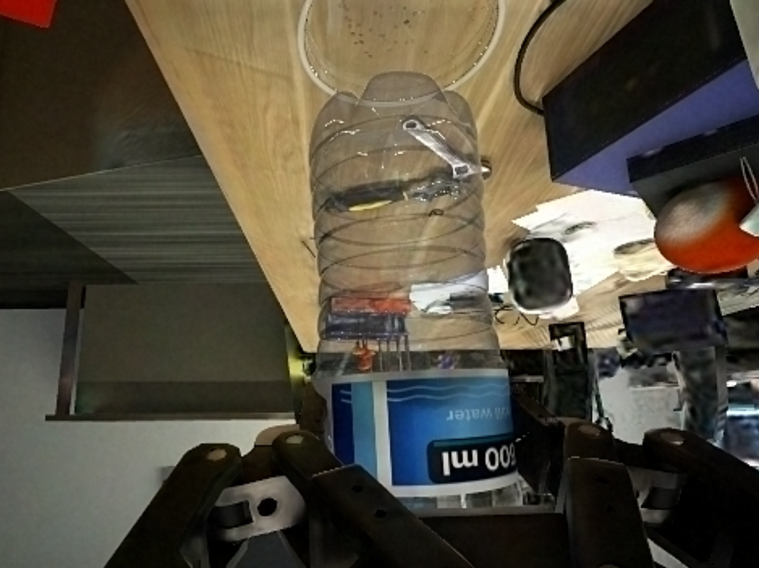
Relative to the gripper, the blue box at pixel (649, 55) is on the right.
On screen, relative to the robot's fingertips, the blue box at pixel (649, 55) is higher.
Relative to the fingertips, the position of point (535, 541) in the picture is lower.
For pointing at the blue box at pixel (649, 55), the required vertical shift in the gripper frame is up.
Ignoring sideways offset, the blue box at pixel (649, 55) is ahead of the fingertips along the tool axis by 0.201 m.
